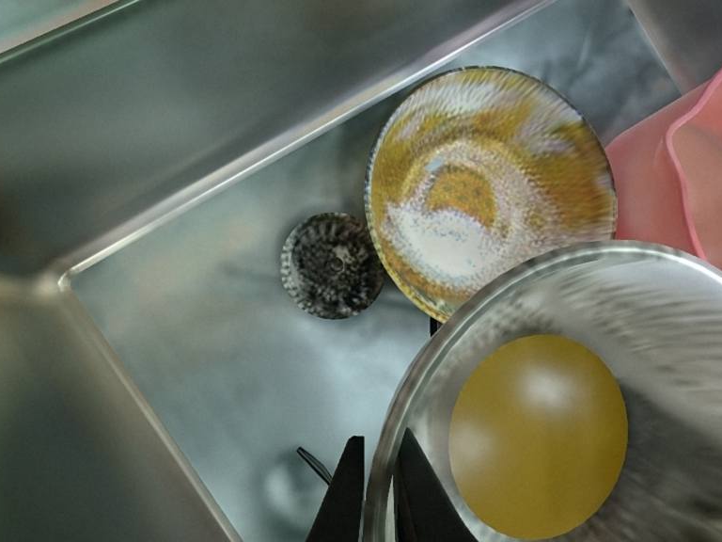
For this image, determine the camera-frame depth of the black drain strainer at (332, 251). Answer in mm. 331 millimetres.
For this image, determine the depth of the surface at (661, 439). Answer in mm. 145 millimetres.
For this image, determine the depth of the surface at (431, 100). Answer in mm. 320 millimetres.
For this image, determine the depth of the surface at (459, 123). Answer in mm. 348 millimetres.
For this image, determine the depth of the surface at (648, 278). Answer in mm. 116 millimetres.
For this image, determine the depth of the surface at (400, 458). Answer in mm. 89 millimetres.
